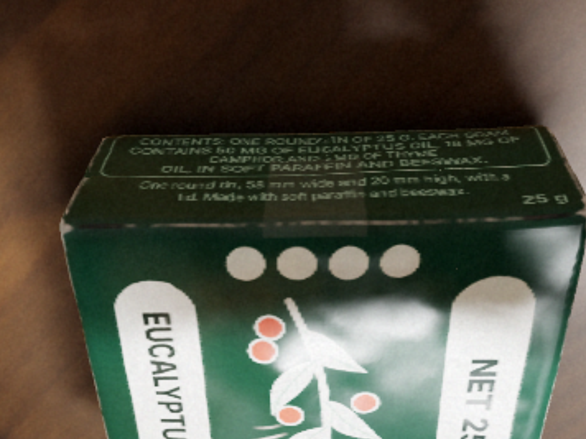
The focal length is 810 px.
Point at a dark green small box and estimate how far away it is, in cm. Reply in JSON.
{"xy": [260, 303], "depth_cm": 9.9}
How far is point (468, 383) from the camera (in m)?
0.107
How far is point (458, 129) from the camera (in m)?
0.113
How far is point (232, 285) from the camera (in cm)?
9.8
